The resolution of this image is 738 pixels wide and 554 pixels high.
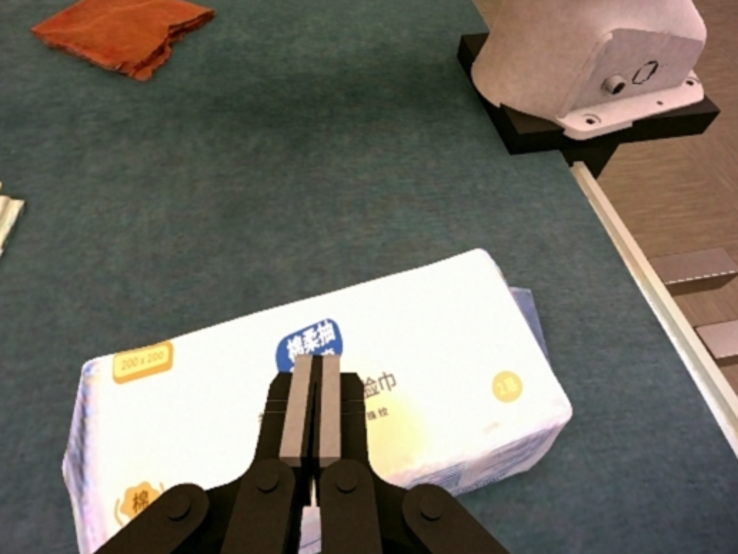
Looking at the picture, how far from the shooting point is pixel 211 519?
95 millimetres

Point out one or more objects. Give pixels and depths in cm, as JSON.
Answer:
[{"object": "orange-brown folded cloth", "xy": [113, 33], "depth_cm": 50.4}]

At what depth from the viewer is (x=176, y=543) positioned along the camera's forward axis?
0.086m

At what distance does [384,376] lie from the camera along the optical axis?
0.650 feet

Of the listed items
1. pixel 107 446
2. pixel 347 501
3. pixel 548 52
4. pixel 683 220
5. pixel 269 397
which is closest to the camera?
pixel 347 501

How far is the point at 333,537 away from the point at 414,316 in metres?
0.135

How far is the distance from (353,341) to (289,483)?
111 mm

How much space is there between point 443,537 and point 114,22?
25.58 inches

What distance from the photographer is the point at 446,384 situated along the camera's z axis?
19.7 cm

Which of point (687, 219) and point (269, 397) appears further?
point (687, 219)

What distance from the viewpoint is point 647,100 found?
43.1cm

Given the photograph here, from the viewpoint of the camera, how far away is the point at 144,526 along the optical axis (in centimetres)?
8.8

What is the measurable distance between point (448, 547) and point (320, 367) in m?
0.057

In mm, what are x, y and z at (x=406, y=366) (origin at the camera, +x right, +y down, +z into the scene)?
(17, 41, 201)

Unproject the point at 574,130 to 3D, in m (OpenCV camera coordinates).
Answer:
(0.186, -0.133, 0.405)

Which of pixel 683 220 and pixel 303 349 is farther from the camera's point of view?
pixel 683 220

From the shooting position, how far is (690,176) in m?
1.498

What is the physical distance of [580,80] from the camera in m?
0.380
